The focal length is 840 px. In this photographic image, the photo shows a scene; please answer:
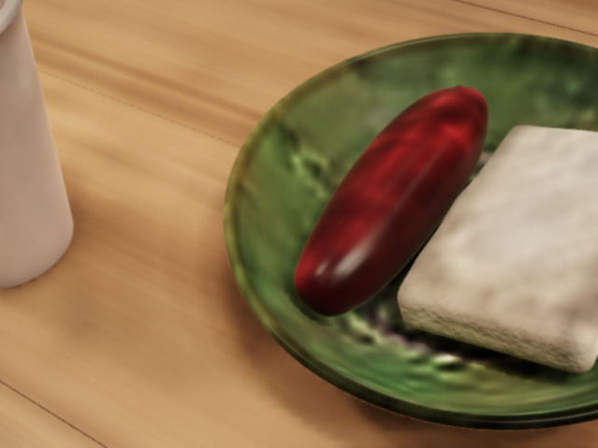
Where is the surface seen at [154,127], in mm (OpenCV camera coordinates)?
(-75, -50, 433)

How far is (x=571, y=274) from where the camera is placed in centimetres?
28.4

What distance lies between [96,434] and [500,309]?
15.6 centimetres

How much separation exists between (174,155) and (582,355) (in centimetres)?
22.6

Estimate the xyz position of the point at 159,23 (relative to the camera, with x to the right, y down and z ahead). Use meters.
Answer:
(-0.083, -0.119, 0.498)

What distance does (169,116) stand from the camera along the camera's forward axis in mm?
438

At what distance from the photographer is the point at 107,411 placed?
32.2cm

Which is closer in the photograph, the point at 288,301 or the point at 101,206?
the point at 288,301

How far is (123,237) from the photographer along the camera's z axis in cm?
38.3

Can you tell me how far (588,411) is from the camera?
0.249 m

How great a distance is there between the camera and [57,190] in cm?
35.9

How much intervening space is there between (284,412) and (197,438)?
0.109 ft

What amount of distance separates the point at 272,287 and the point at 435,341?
2.55 inches

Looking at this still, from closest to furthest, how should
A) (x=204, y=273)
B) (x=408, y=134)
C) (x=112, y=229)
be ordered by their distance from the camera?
1. (x=408, y=134)
2. (x=204, y=273)
3. (x=112, y=229)

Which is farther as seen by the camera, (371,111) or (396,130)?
(371,111)

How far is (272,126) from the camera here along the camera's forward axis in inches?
14.17

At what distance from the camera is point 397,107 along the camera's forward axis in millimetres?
388

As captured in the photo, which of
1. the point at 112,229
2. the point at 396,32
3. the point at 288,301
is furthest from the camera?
the point at 396,32

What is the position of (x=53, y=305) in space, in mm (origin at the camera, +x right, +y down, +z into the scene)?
(-106, 35, 360)

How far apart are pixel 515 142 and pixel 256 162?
0.107 m

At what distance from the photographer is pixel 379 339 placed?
31.7 cm

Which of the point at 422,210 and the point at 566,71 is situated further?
the point at 566,71

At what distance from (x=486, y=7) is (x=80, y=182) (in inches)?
9.66
